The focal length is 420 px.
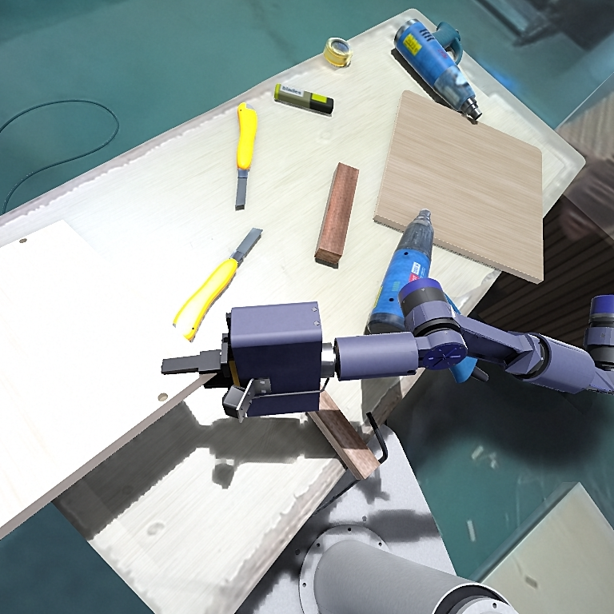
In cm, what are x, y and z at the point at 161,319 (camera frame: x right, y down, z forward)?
(-16.3, 1.4, 47.6)

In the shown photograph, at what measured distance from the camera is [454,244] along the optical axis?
77.5 cm

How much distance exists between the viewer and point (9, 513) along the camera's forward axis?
1.123 ft

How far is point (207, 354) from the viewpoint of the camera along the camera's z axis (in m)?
0.43

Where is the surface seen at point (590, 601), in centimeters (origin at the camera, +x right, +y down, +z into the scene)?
(93.1, 96.8, 138.9)

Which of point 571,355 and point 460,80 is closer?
point 571,355

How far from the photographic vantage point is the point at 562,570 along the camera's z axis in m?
1.41

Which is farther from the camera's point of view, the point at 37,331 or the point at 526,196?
the point at 526,196

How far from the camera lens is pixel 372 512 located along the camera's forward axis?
3.566 feet

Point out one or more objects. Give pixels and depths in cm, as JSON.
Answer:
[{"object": "brown wooden block", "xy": [338, 434], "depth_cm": 56.8}, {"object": "yellow utility knife", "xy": [246, 129], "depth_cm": 74.6}, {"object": "tan square wooden board", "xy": [469, 205], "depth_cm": 82.5}]

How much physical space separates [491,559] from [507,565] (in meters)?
0.06

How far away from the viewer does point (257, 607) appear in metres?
0.94

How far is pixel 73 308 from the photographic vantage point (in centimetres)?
48.6

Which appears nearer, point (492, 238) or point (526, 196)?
point (492, 238)

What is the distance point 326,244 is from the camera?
68.1 cm

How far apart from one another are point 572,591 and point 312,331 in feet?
5.29

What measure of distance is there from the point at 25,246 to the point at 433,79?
33.64 inches

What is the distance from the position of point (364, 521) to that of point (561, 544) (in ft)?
2.81
